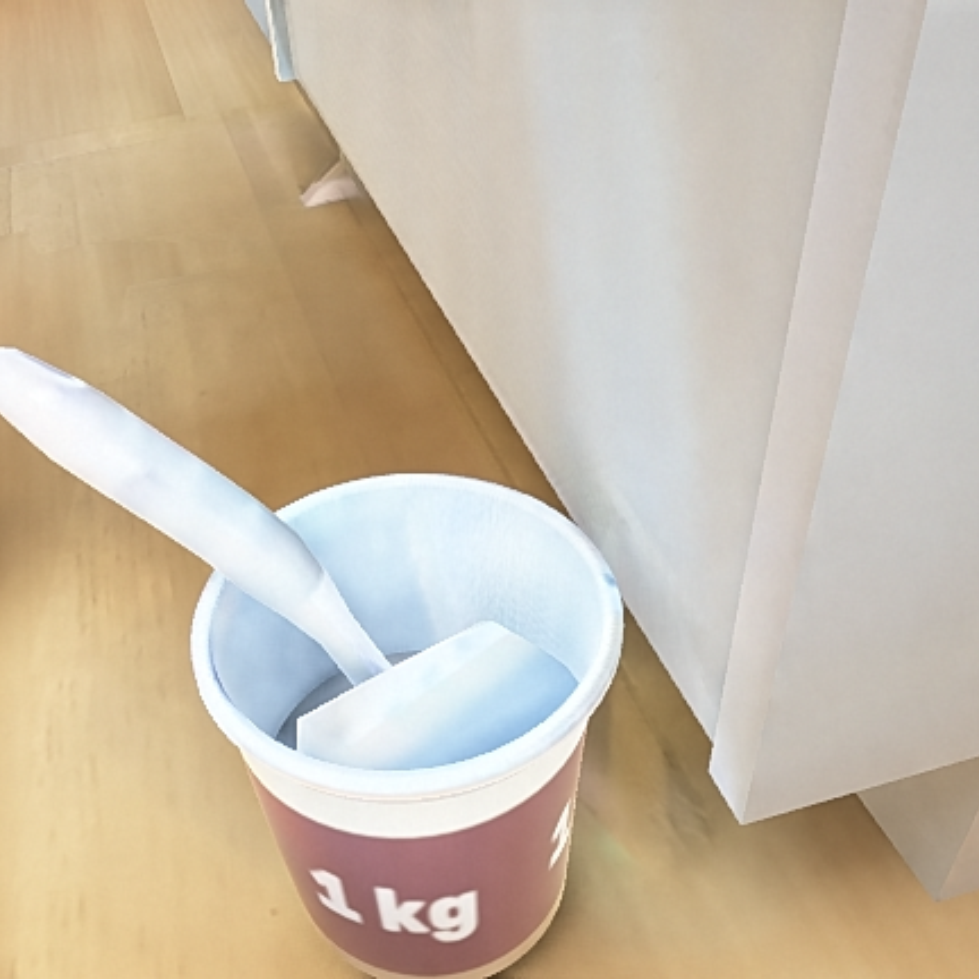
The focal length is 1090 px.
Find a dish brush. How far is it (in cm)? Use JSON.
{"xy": [73, 422], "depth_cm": 29.9}
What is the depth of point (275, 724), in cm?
39.8
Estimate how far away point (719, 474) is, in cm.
27.5
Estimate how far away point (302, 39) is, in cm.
71.4
